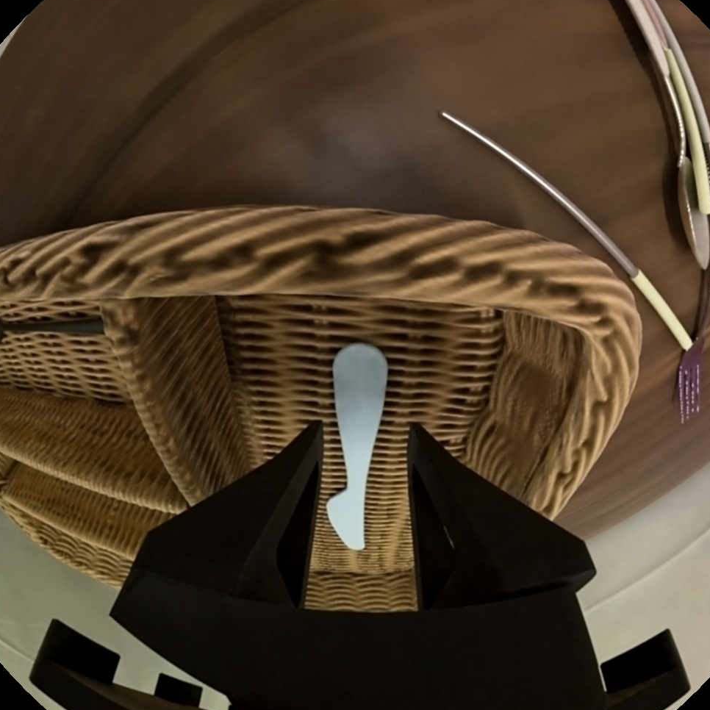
Prompt: Is the cream-handled chopstick at x=650, y=289 or the purple fork at x=692, y=354 the nearer one?
Response: The cream-handled chopstick is closest.

Prompt: Is point x=170, y=334 nearer to the point the photo was taken from than point x=479, y=459?
Response: yes

Prompt: Find the distance between the light blue knife at x=353, y=384 and the camera. In inches, please. Roughly is fine.
Response: About 5 inches.

Prompt: I'm checking: point x=376, y=379 further than 2 inches from the camera?
Response: yes

Prompt: Please report the distance between the lens and point x=527, y=417. In inches, please. Roughly is fine.
Response: I'd say 4 inches.

Prompt: Find the distance between the light blue knife at x=353, y=384 and the cream-handled chopstick at x=650, y=289. In inches, please. Roughly is fine.
Response: Around 6 inches, point to point.

Prompt: depth of point x=88, y=112
In inches, please. Roughly is fine.
Response: Maybe 3 inches.

Prompt: Tell me how far it is between point x=170, y=334 and the purple fork at x=692, y=354. In inches, please. Roughly is fine.
Response: Estimated: 10 inches.

